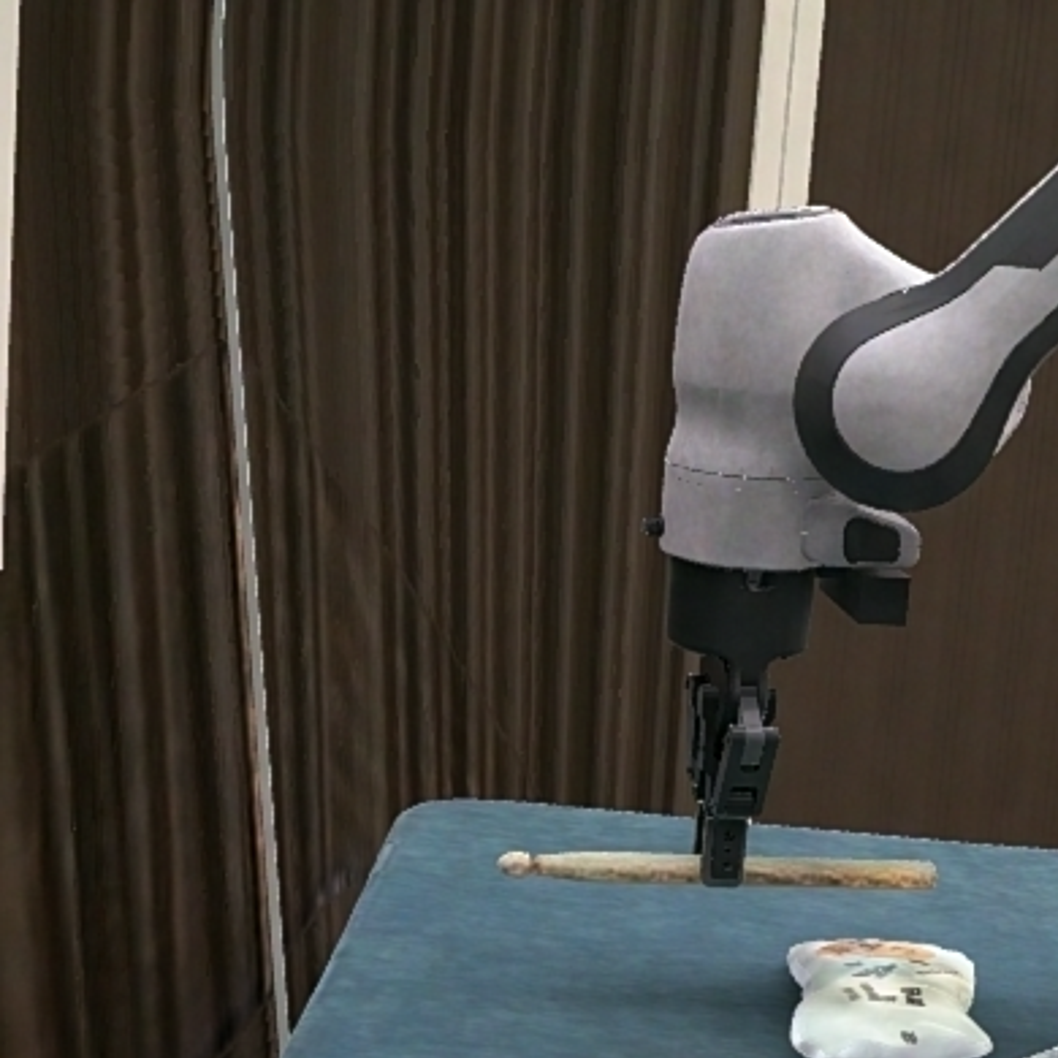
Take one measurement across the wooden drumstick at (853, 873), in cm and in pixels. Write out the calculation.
Real span ~ 10.5 cm
Edges: (743, 871), (935, 876)
Span in the image = sqrt((935 - 743)**2 + (876 - 871)**2) = 192 px
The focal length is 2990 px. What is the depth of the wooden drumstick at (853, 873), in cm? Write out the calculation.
Depth = focal length * real span / span in the image = 2990 * 10.5 / 192 = 163.5 cm
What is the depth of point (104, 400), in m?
1.75
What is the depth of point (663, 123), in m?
2.15
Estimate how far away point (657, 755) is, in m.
2.29
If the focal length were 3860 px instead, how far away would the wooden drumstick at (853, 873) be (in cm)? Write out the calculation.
Depth = focal length * real span / span in the image = 3860 * 10.5 / 192 = 211.1 cm
